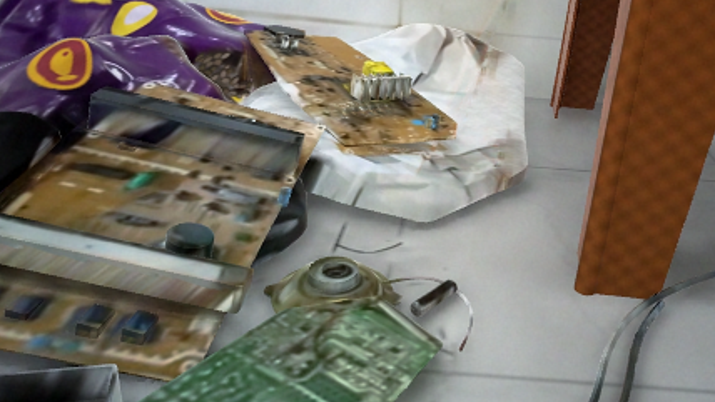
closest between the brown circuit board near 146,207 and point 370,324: Point 370,324
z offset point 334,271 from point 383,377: 99 mm
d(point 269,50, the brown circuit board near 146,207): 298 mm
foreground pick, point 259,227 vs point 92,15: Point 259,227
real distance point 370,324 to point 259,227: 135 mm
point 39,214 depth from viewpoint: 521 mm
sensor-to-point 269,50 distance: 765 mm
